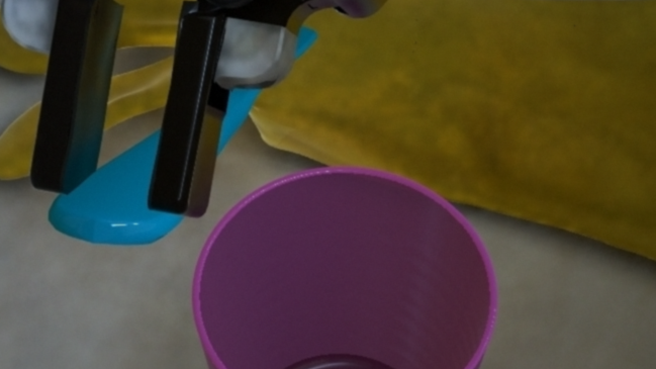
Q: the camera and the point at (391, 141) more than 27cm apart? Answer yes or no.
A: yes
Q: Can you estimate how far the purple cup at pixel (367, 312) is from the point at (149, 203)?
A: approximately 21.5cm
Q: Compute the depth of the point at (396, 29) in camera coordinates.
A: approximately 65.5cm
